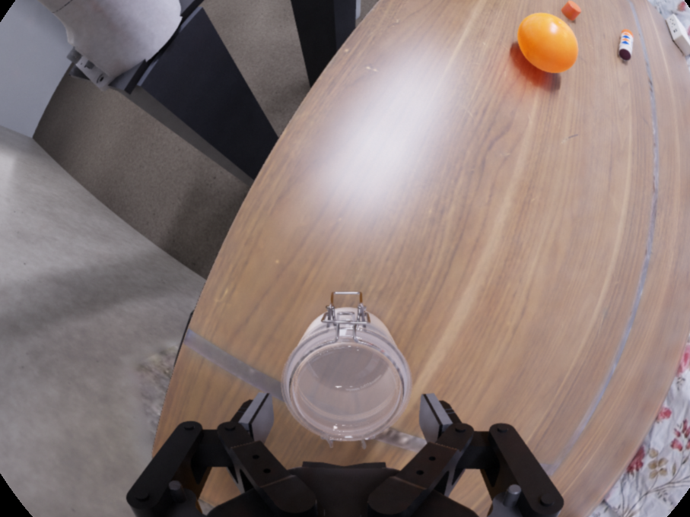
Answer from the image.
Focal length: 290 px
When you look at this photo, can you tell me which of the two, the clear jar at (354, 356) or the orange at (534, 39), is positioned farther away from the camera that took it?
The orange.
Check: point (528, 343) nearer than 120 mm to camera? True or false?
False.
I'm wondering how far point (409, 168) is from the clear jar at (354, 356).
169 mm.
